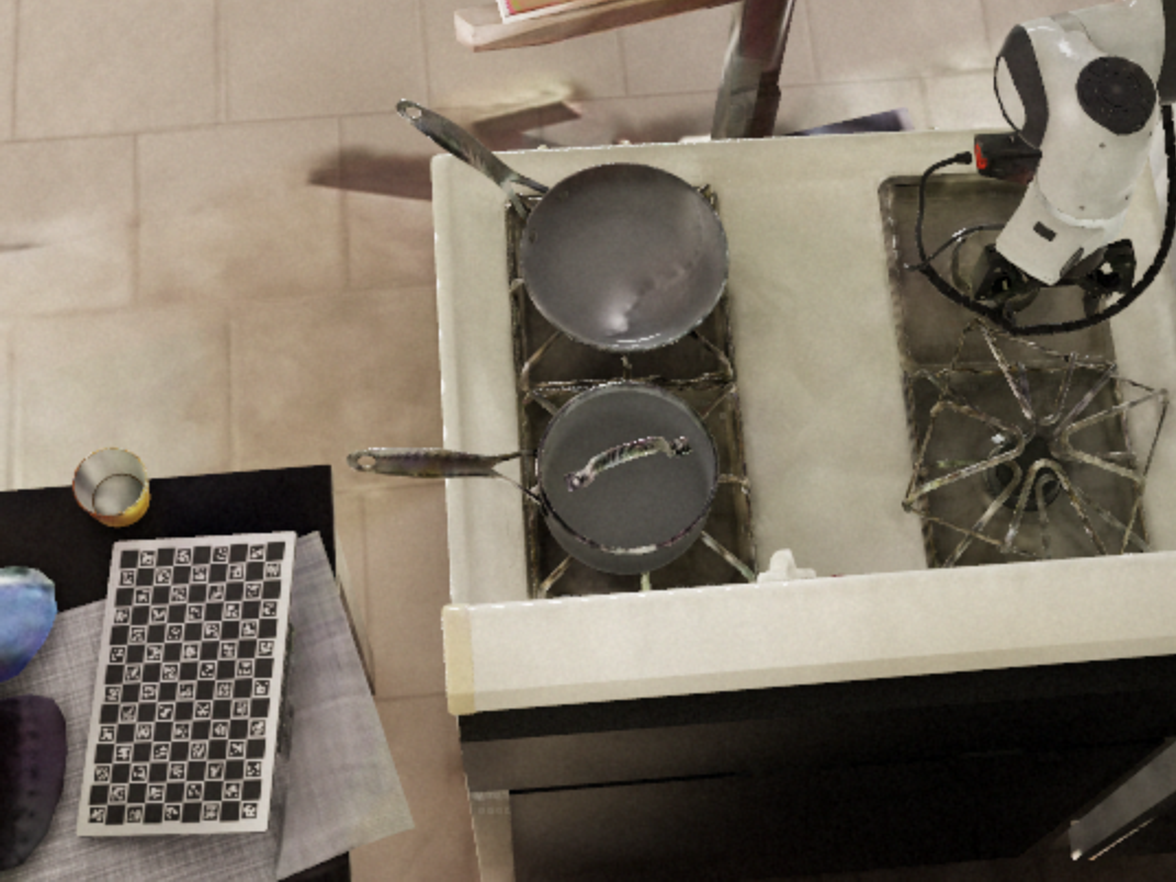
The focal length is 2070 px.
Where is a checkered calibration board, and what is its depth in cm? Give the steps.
Position in the image: (198, 619)
Endpoints: (181, 833), (195, 537)
Size in pixels = sqrt((195 - 181)^2 + (833 - 537)^2) = 296 px
Real size ≈ 29.8 cm
Depth = focal length * real size / size in pixels = 2070 * 29.8 / 296 = 208.4 cm
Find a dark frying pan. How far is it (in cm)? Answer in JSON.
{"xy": [591, 275], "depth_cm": 207.1}
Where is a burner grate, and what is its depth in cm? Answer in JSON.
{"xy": [525, 380], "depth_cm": 204.8}
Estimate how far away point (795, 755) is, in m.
2.052
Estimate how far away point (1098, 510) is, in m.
2.019
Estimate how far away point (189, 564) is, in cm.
210.2
